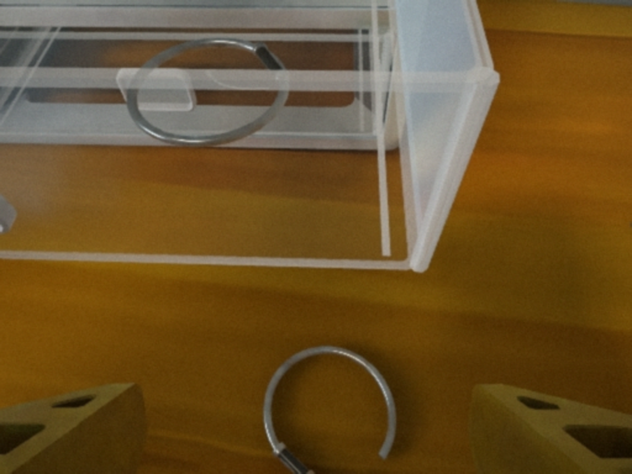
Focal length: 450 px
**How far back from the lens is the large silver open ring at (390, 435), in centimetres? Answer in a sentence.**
It's 15.9 centimeters away.

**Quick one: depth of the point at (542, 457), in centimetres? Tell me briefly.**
Depth: 6.3 centimeters.

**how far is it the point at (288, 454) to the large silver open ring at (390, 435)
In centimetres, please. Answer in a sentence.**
I get 3.6 centimeters.

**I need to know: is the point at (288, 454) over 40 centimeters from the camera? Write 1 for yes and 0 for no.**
0

